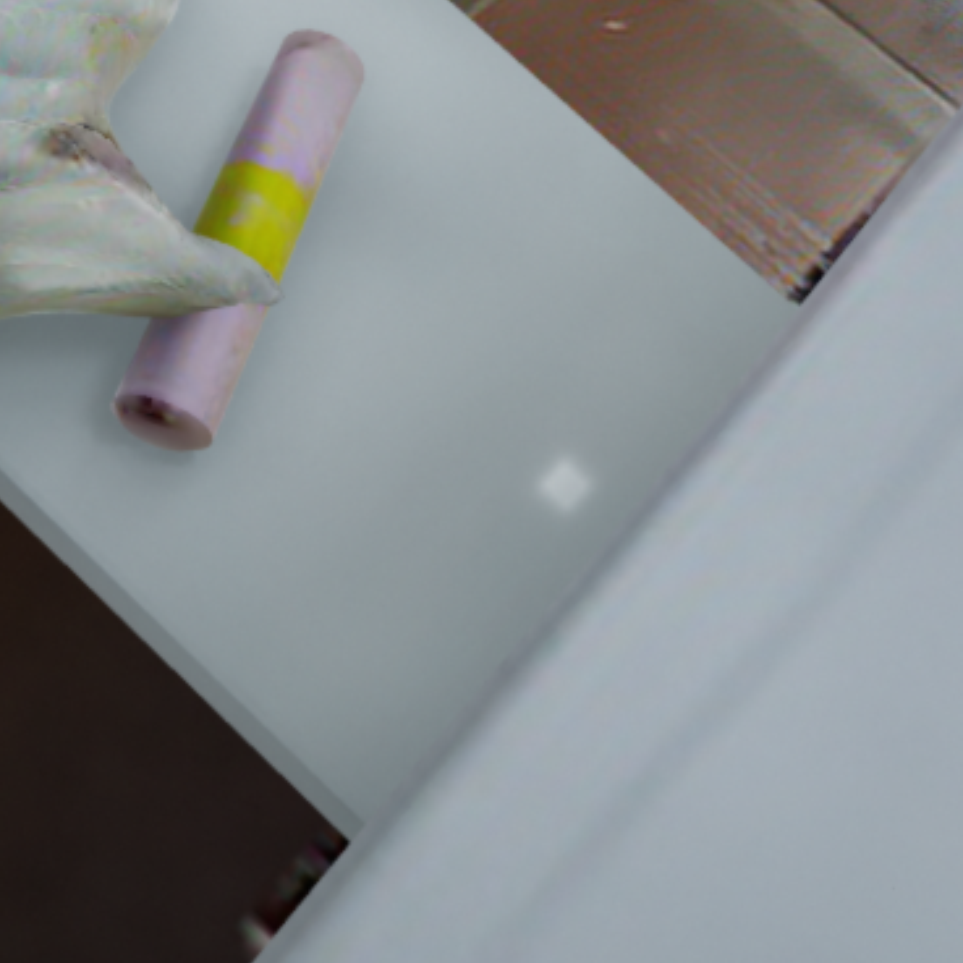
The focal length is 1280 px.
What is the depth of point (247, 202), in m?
0.40
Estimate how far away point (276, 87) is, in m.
0.42
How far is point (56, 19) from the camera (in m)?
0.39
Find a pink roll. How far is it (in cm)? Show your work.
Pixel: (304, 124)
Edges: (241, 129), (326, 170)
Apparent size = √((326 − 241)² + (170 − 129)²) = 94 px
Real size ≈ 3.0 cm
Distance = focal length × real size / apparent size = 1280 × 3.0 / 94 = 40.9 cm
